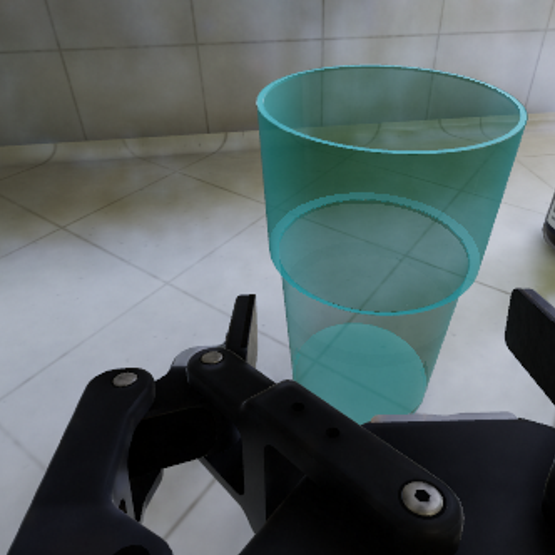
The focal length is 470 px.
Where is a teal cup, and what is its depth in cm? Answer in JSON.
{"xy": [371, 288], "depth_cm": 14.6}
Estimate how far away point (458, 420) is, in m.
0.094
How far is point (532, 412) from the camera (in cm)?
21.5
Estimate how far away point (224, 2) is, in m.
0.384
